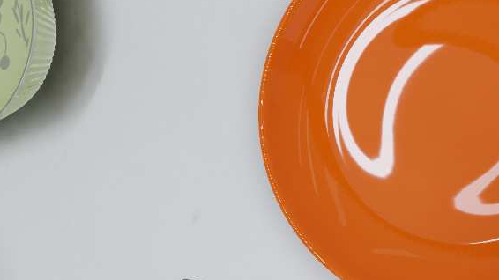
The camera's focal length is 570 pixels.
How far does the spot at pixel column 296, row 75 sit from the gripper fingertips, in metres? Tell me briefly. About 0.141 meters from the spot at pixel column 296, row 75.
Still short of the spot at pixel column 72, row 246 after the jaws advance 0.2 meters straight ahead? Yes or no? No
left shift needed to align gripper with the spot at pixel column 72, row 246? Yes or no? Yes
Could you work out how far sideways the hand has to go to line up with the spot at pixel column 474, row 168, in metres? Tell me briefly. 0.068 meters right, roughly.
How much farther forward along the tool axis is the spot at pixel column 474, row 168 than the fingertips, in metres? Tell me briefly. Around 0.089 meters to go.
